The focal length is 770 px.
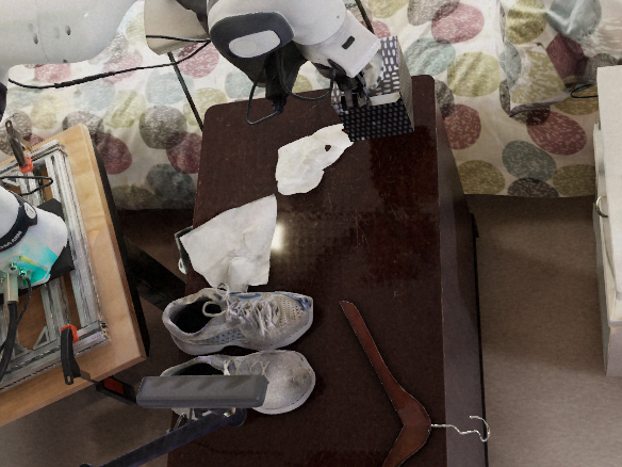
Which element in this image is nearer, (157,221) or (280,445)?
(280,445)

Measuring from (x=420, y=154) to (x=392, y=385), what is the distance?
434 millimetres

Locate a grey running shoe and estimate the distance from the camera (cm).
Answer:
(249, 321), 130.9 cm

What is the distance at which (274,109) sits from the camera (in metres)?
1.115

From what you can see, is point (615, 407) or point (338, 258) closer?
point (338, 258)

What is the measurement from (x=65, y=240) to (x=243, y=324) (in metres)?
0.499

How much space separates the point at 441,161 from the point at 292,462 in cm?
64.0

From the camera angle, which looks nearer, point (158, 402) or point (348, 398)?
point (158, 402)

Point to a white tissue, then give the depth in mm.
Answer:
(214,242), 1476 mm

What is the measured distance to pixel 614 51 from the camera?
1.600 metres

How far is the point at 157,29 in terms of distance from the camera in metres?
1.658

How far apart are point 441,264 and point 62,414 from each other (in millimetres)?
1473

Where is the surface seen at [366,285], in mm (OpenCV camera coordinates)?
(98, 91, 1347)

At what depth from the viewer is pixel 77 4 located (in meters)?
0.978

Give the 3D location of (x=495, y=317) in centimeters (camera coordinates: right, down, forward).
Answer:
(49.7, 22.5, 205.8)

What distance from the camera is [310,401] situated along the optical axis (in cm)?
129.5

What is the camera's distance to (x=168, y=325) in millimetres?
1315

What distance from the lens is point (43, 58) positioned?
1.004 meters

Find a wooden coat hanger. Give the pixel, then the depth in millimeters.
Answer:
[409,441], 1207 millimeters

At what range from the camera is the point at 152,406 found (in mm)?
992
